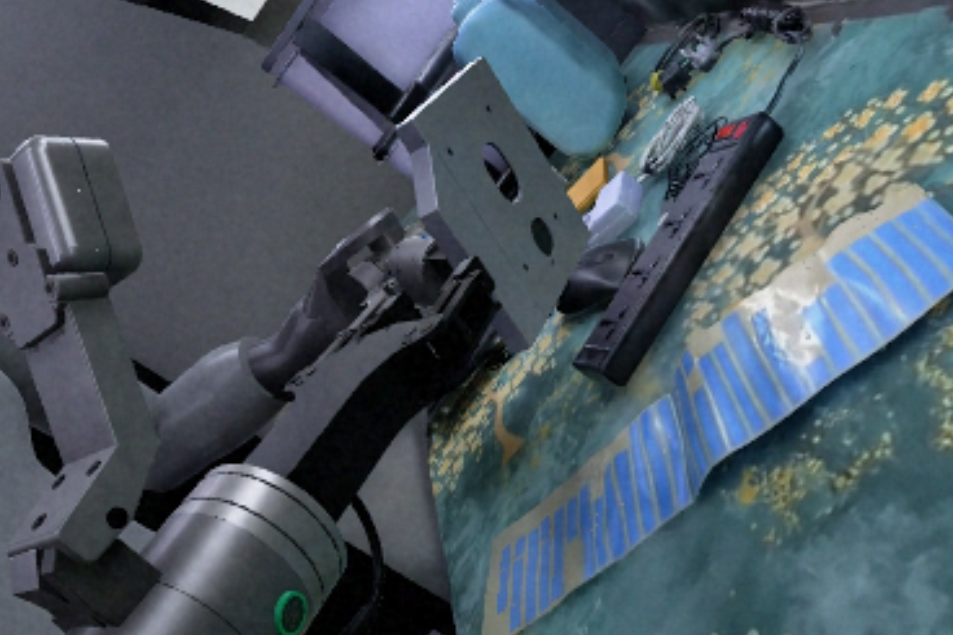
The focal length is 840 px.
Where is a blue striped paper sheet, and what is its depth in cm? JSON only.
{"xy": [853, 307], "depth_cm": 42.8}
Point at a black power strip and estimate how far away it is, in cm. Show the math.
Location: (749, 154)
Edges: (595, 380), (765, 111)
Size in the image = sqrt((765 - 595)**2 + (380 - 111)**2) = 318 px
Real size ~ 23.5 cm
Distance = focal length * real size / size in the image = 840 * 23.5 / 318 = 62.1 cm
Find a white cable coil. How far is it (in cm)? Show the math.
Location: (679, 125)
Edges: (642, 171), (698, 106)
Size in the image = sqrt((698 - 642)**2 + (171 - 106)**2) = 86 px
Real size ~ 7.6 cm
Distance = focal length * real size / size in the image = 840 * 7.6 / 86 = 74.2 cm
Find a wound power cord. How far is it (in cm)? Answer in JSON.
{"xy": [760, 19], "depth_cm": 74.8}
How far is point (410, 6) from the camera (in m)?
1.16
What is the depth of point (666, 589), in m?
0.43
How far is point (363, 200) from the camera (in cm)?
211.9
